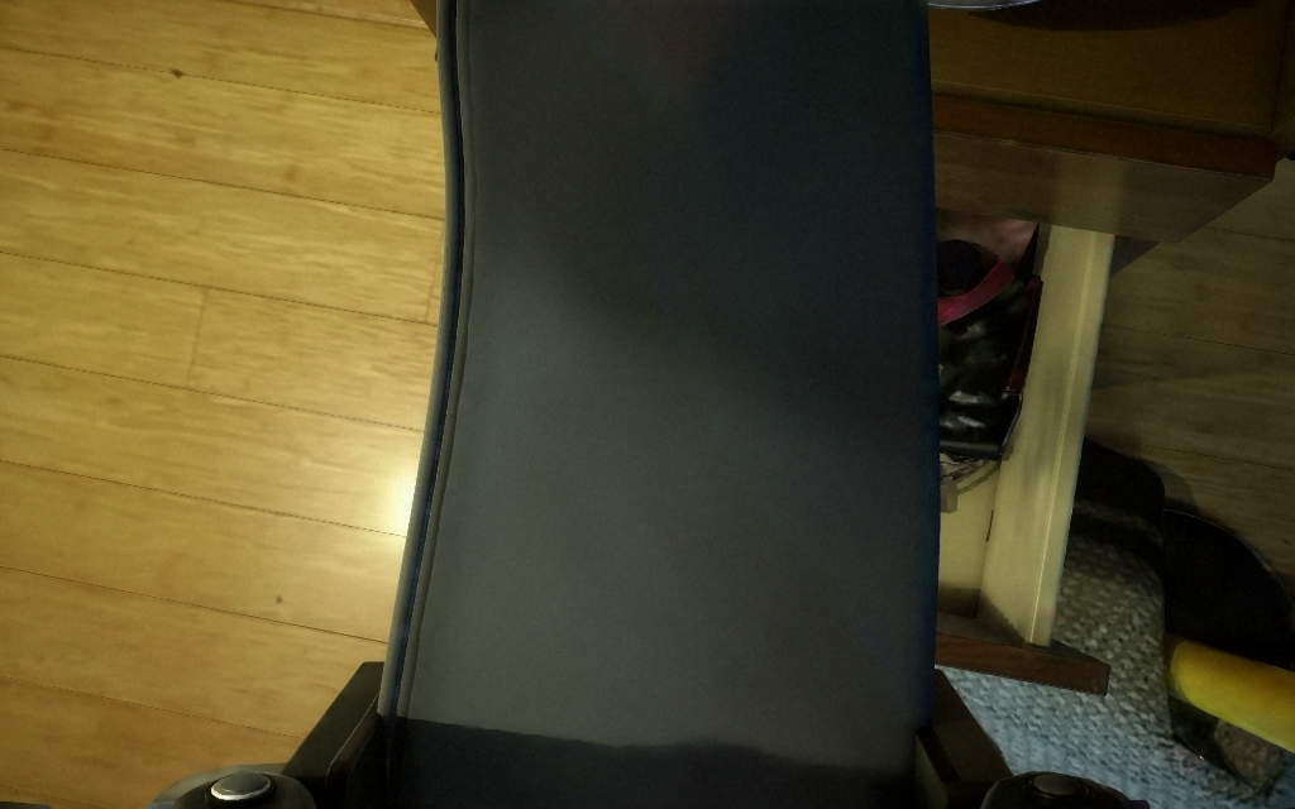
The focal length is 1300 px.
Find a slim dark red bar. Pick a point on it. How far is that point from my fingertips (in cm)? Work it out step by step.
Where the fingertips would meet: pixel (650, 732), depth ≈ 15.9 cm
Slim dark red bar: pixel (1021, 350), depth ≈ 77.7 cm
Ahead = object depth − fingertip depth = 77.7 − 15.9 = 61.8 cm
Right of the fingertips ≈ 22.3 cm
Down from the fingertips ≈ -7.3 cm
Straight-line distance = √(ahead² + right² + down²) = √(61.8² + 22.3² + (-7.3)²) = 66.1 cm
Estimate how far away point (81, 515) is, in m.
1.70
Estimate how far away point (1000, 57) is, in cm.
52.2
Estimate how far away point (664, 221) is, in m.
0.13
